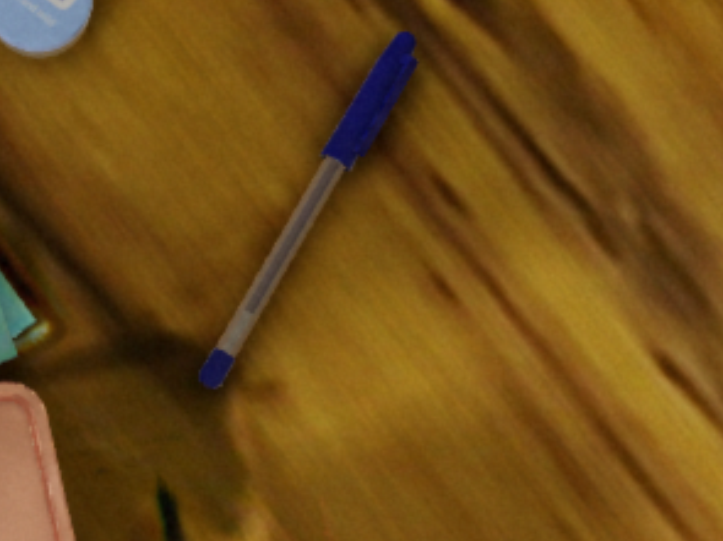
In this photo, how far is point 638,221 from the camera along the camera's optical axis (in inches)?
82.98

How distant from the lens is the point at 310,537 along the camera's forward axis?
2.08 m

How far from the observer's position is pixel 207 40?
6.947 feet

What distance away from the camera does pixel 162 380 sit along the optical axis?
2.09 metres

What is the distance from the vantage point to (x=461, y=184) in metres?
2.11

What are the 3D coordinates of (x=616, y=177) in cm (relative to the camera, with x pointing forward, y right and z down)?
(211.1, 9.0, -3.3)

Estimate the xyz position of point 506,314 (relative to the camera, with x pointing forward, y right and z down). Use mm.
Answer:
(2098, 51, 15)

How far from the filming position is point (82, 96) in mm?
2111

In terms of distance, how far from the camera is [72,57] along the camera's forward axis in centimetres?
211.5

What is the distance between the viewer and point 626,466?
6.848 ft

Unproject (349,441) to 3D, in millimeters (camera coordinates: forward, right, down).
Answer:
(2086, -4, 60)

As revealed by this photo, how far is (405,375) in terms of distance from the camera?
6.864 feet
